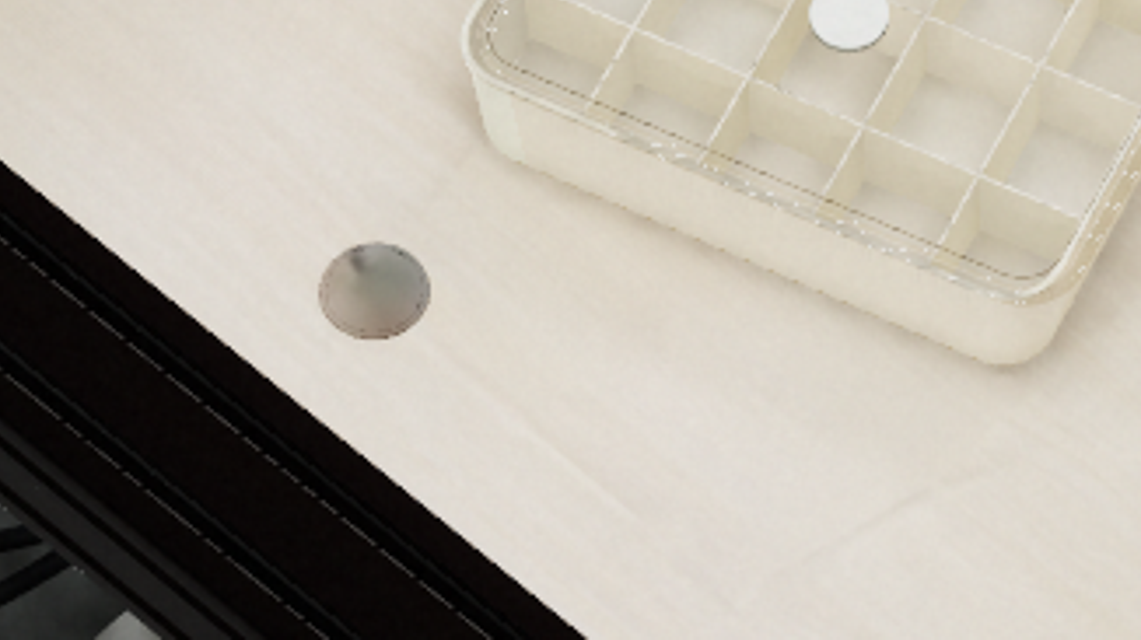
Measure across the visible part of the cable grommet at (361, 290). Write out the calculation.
Real span ~ 5.0 cm
Edges: (319, 290), (430, 290)
Span in the image = 430 - 319 = 111 px
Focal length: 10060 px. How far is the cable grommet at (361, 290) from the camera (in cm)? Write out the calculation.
Distance = focal length * real span / span in the image = 10060 * 5.0 / 111 = 453.2 cm
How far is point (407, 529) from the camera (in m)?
2.782
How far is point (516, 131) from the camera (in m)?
4.505
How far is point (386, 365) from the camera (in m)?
4.478
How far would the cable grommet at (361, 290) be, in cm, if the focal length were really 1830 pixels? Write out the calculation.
Distance = focal length * real span / span in the image = 1830 * 5.0 / 111 = 82.4 cm
